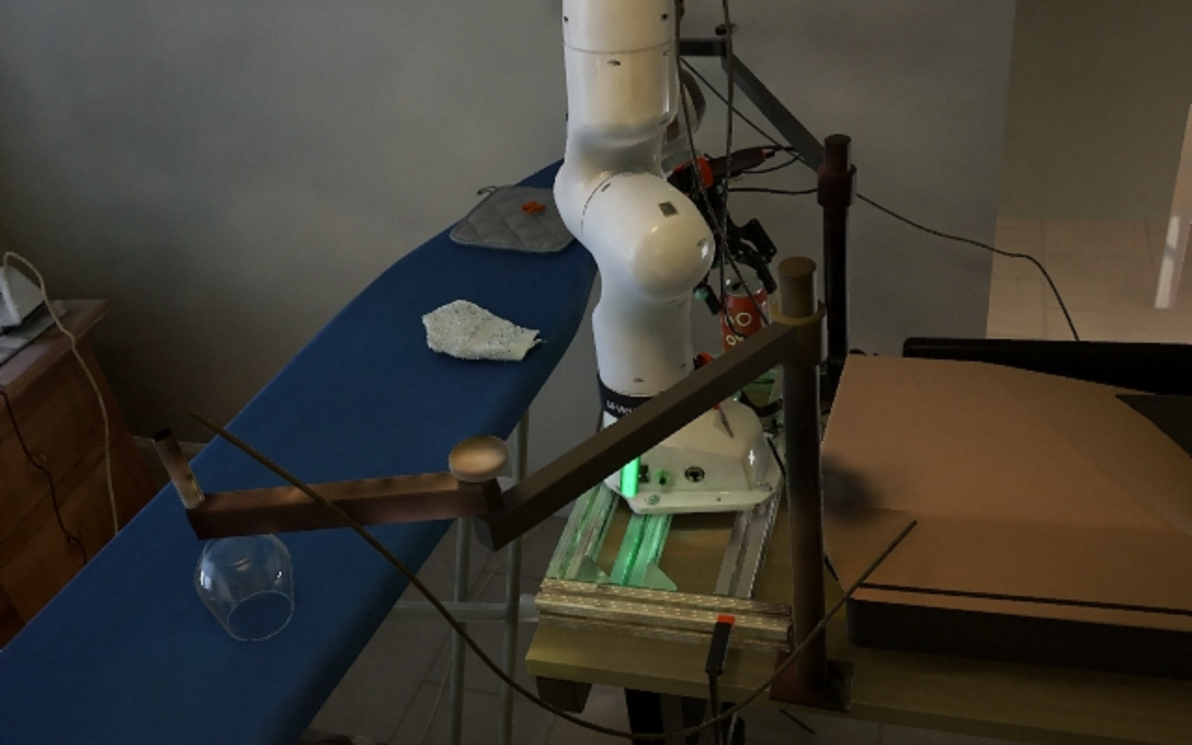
- how long is the thing, the white towel
Use m. Number only.
= 0.16
- When you look at this photo, can you tell me which of the two, the white towel or the glass cup, is positioned farther away from the camera that took it?
= white towel
